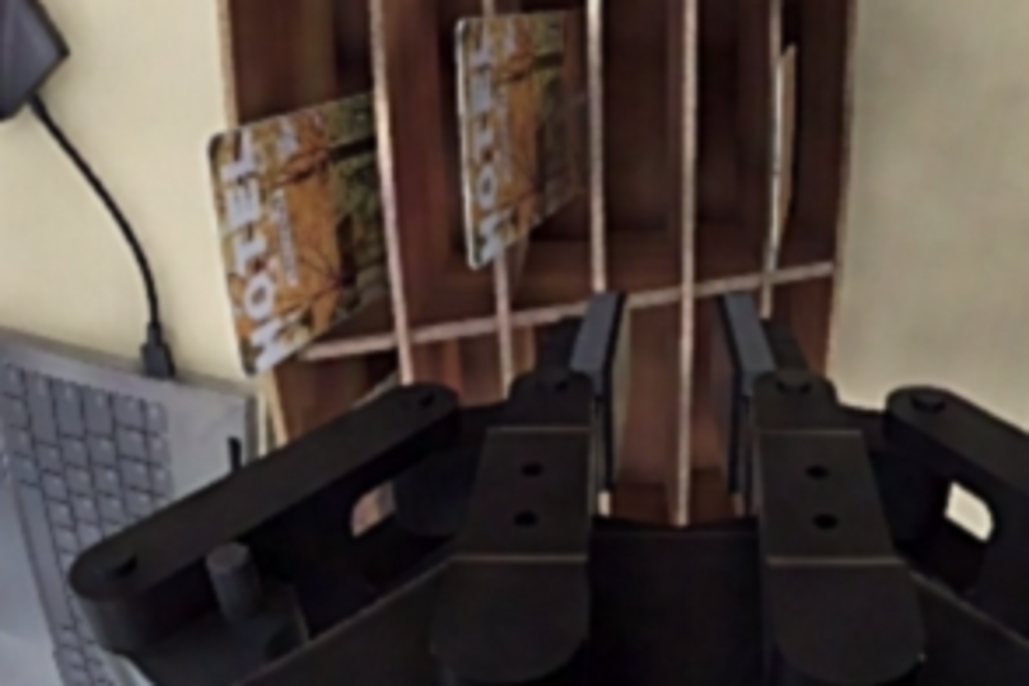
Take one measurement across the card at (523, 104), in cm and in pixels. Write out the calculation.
Real size ≈ 5.3 cm
Opposite edges: (521, 14), (528, 229)
Size in the image = √((528 - 521)² + (229 - 14)²) = 215 px
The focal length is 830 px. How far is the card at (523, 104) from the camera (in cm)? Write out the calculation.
Depth = focal length · real size / size in the image = 830 · 5.3 / 215 = 20.5 cm
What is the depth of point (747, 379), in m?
0.122
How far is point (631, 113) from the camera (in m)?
0.260
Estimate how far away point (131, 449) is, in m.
0.330
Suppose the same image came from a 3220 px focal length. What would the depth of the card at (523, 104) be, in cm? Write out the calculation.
Depth = focal length · real size / size in the image = 3220 · 5.3 / 215 = 79.4 cm
